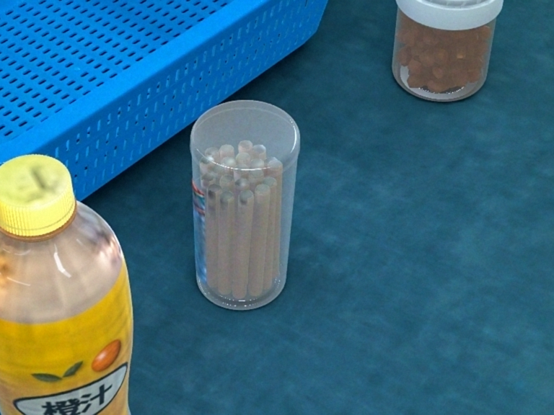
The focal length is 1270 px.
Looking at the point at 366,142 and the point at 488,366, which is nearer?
the point at 488,366

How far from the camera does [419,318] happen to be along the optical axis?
70.3 centimetres

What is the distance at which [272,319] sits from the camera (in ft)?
2.30

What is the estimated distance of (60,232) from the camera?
1.524ft

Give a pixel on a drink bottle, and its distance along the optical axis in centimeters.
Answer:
(37, 293), 46.7 centimeters

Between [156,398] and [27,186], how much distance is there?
0.23 metres

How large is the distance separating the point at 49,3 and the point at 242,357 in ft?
1.14

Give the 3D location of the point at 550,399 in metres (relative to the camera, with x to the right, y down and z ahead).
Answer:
(0.143, 0.101, 0.665)

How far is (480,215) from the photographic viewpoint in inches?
29.98

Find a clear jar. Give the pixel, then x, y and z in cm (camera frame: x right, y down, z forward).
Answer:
(241, 260), at (-1.9, 2.8, 67.3)

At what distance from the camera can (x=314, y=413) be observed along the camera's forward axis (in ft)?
2.15

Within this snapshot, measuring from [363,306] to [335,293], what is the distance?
0.058 ft

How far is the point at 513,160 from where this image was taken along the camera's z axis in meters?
0.80

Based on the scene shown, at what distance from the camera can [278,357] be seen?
682 millimetres

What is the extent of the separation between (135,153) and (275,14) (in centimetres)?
12.6

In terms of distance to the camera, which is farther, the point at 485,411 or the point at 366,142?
the point at 366,142

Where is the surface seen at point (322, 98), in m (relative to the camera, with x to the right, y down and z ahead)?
(0.030, -0.072, 0.837)

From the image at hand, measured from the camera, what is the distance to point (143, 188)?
0.77 metres

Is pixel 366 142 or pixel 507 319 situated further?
pixel 366 142
